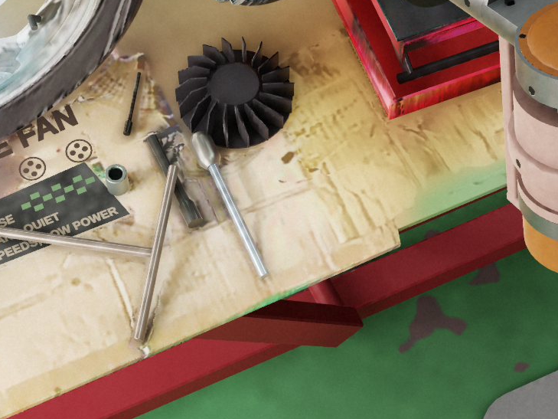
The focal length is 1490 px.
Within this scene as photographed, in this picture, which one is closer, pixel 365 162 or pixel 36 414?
pixel 365 162

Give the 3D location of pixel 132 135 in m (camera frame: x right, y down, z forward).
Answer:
(-0.156, -0.078, 1.587)

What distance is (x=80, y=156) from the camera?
157.5 cm

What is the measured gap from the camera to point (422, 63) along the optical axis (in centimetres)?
162.4

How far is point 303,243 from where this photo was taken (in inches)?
60.17

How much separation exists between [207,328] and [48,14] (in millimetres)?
352

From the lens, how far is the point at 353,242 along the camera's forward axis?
1529mm

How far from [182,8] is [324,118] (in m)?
0.213

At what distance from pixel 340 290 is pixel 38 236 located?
0.744 m

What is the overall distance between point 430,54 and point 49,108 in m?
0.418

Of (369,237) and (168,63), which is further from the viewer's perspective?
(168,63)

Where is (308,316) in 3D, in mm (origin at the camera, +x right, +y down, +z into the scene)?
(40, 146, 2021)

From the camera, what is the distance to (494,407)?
83.79 inches

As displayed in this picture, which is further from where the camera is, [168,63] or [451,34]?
[168,63]

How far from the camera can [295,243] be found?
1.528m

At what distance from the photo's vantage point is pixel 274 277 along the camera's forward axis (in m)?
1.510

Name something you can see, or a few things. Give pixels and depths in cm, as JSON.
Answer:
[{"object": "long bolt", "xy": [128, 124], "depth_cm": 158.4}, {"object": "cooling fan", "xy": [247, 90], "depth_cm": 157.6}, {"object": "short socket", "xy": [116, 178], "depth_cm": 153.5}]

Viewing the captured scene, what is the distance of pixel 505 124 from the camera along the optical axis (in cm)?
86.1
